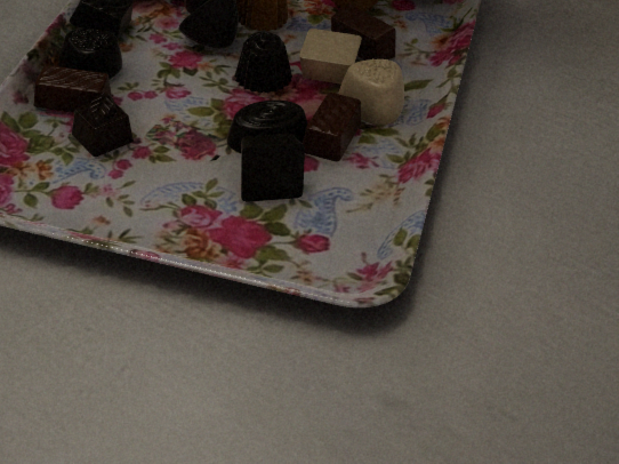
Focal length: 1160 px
Input: What width must the gripper clear to close on the dark chocolate at (278, 174)? Tell me briefly.
Output: About 27 millimetres, judging by the image.
Input: gripper aperture needed for the dark round chocolate at (260, 55)? Tell me briefly.
Output: I'd say 26 millimetres.
